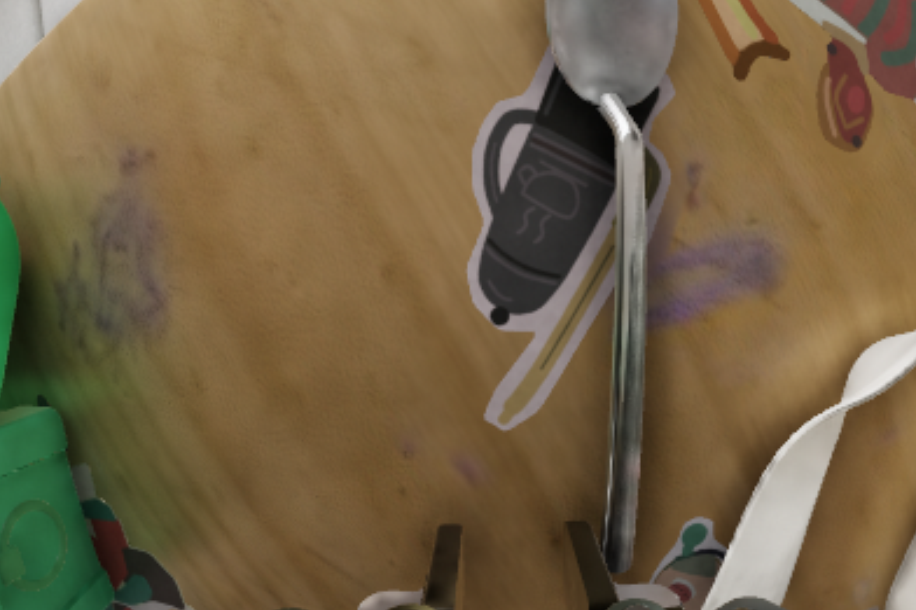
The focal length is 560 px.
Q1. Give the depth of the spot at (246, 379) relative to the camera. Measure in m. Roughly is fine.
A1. Roughly 0.13m.

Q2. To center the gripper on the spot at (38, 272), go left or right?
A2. That's left.

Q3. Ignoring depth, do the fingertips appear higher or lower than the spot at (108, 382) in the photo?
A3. In the photo, the fingertips appear lower than the spot at (108, 382).

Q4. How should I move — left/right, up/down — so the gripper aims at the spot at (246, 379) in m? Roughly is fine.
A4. The move is 0.07m to the left and 0.04m up.

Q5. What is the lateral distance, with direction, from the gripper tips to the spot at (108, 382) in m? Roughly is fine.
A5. Estimate: 0.12m to the left.

